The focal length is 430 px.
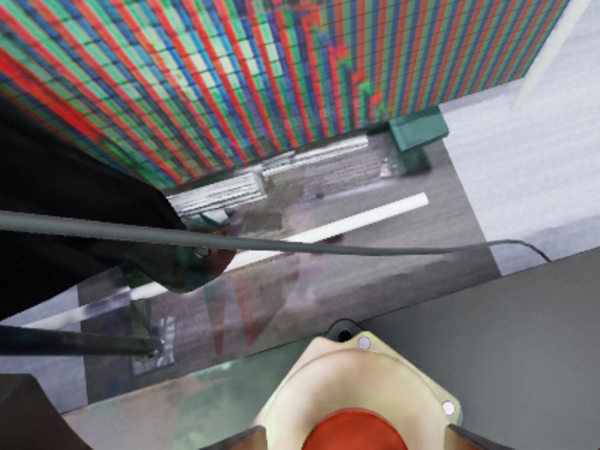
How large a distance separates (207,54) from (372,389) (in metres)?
0.649

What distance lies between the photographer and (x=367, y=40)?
0.753m

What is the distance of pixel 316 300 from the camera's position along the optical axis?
1093 millimetres

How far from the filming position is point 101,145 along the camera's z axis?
840mm

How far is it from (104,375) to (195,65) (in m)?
0.788

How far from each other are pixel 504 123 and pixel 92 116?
3.358ft

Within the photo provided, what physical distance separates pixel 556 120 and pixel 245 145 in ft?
2.908

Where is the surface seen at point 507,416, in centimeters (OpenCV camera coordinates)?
(10.9, 10.1, 21.9)

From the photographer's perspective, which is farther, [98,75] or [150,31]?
[98,75]

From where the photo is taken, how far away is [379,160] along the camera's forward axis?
118.1cm

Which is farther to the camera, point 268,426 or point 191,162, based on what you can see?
point 191,162

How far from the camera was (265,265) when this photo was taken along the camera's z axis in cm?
113.7

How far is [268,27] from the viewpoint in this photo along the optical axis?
2.210 feet

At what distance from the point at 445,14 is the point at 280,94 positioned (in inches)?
13.43

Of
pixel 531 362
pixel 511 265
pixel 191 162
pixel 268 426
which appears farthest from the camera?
pixel 511 265

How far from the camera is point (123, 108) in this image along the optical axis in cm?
76.6

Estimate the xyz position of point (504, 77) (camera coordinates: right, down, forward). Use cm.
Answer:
(51.9, -37.5, 101.5)

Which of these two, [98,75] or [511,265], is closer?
[98,75]

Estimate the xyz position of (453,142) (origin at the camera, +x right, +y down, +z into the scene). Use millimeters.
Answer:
(439, -236, 1169)

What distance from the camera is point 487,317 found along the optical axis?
0.235 metres

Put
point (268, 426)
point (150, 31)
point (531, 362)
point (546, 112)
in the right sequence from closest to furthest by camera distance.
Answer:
point (268, 426)
point (531, 362)
point (150, 31)
point (546, 112)

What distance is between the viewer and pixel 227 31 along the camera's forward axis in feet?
2.180

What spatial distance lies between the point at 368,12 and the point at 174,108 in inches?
15.08
